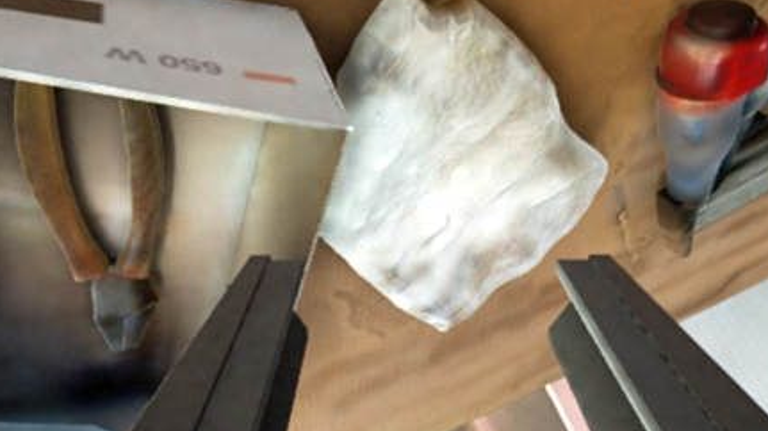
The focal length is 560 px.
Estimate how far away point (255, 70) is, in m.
0.191
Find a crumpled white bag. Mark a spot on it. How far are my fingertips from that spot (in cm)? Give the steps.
Where the fingertips would meet: pixel (428, 290), depth ~ 13.3 cm
Crumpled white bag: pixel (451, 145), depth ~ 30.8 cm
Ahead = object depth - fingertip depth = 30.8 - 13.3 = 17.5 cm
Right of the fingertips ~ 2.6 cm
Down from the fingertips ~ -4.6 cm
Distance = sqrt(ahead**2 + right**2 + down**2) = sqrt(17.5**2 + 2.6**2 + (-4.6)**2) = 18.3 cm
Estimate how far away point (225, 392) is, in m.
0.084
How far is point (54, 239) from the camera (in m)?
0.270
